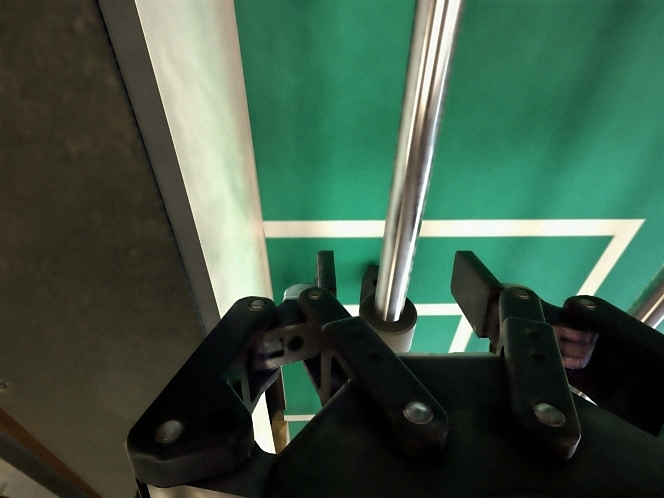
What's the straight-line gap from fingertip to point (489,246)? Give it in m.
0.137 meters
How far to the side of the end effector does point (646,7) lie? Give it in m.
0.124 meters right
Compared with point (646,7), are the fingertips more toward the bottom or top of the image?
bottom
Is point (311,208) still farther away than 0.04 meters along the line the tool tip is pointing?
yes
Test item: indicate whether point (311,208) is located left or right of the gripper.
left
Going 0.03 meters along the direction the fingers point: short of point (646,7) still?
yes
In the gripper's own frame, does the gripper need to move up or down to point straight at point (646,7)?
up
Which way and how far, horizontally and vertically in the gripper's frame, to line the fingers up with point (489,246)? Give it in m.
0.090 meters right, 0.032 meters down
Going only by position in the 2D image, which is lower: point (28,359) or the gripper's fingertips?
point (28,359)
